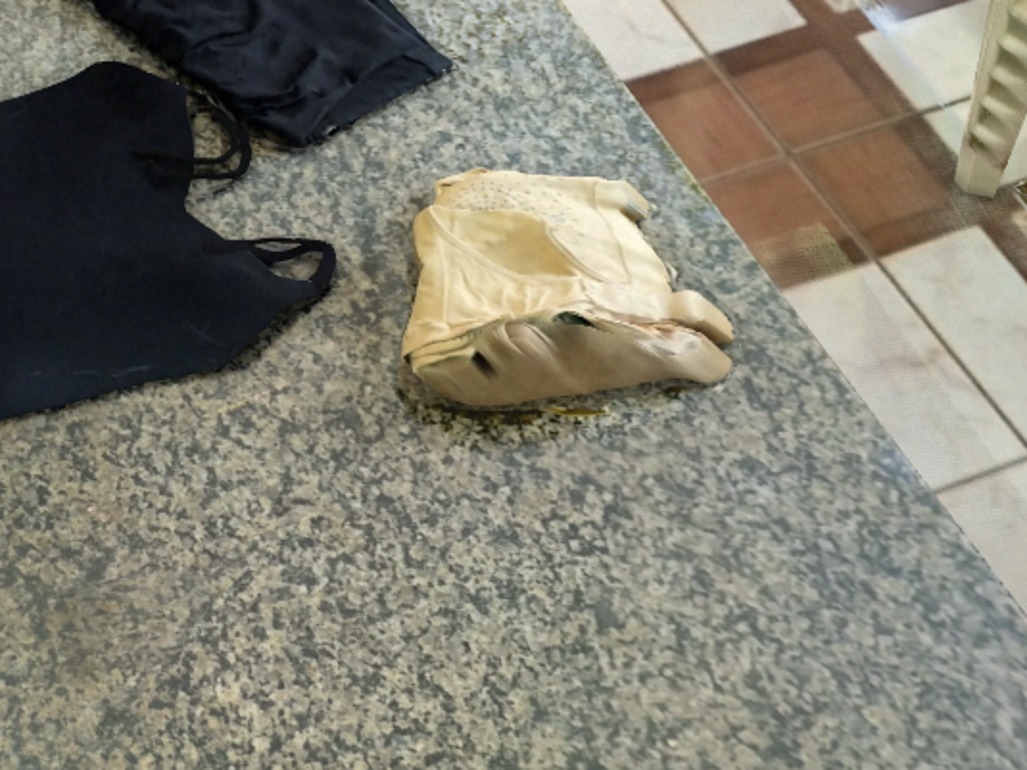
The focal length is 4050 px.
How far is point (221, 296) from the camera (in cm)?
325.5
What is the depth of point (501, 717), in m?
3.021
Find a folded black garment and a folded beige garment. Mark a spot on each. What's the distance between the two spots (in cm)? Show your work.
Folded black garment: at (306, 12), depth ≈ 349.0 cm
Folded beige garment: at (500, 292), depth ≈ 326.5 cm
Difference across the image ≈ 29.3 cm
Depth difference = 349.0 − 326.5 = 22.5 cm
Total distance = √(difference across the image² + depth difference²) = √(29.3² + 22.5²) = 36.9 cm
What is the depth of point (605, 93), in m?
3.499
